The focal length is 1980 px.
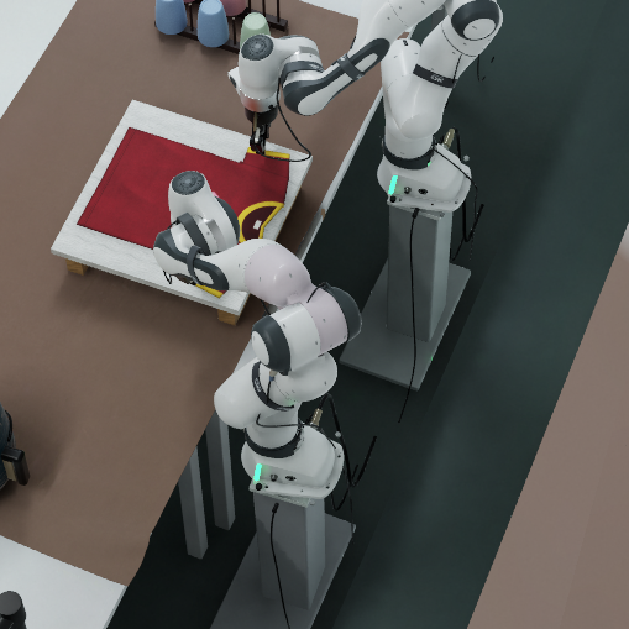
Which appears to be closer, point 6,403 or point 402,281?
point 6,403

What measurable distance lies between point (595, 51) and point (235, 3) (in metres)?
1.400

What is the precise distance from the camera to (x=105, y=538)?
416.4 cm

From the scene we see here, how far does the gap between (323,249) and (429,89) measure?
1135mm

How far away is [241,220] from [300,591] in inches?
37.22

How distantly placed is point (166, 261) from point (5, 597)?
2.595ft

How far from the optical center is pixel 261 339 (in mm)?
3732

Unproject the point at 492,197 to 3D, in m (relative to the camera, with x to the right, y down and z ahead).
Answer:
(0.497, -0.328, 5.539)

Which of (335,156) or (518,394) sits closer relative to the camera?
(335,156)

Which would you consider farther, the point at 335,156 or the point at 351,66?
the point at 335,156

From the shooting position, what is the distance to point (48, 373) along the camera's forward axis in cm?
438.1

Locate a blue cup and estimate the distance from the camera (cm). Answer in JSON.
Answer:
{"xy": [219, 29], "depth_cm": 478.4}

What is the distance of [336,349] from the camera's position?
17.331 feet

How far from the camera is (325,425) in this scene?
516.2 centimetres

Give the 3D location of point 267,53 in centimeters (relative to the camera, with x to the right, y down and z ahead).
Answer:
(-10.0, -55.5, 422.0)

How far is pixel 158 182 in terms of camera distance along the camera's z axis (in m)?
4.514

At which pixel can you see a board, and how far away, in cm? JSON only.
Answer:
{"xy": [94, 251], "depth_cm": 442.1}

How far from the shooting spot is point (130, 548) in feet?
13.620

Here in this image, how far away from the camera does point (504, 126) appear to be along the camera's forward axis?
566.7 centimetres
